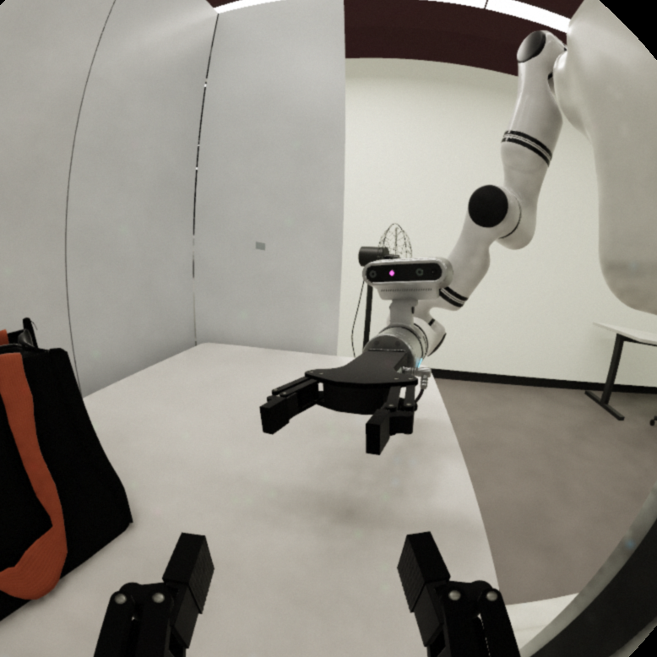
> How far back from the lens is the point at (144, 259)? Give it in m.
Approx. 0.602 m
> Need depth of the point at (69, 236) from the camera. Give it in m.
Approx. 0.394 m
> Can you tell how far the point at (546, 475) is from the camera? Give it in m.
Approx. 1.295 m
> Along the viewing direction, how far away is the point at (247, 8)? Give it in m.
Approx. 0.596 m
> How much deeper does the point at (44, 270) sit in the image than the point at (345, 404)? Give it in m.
Approx. 0.132 m
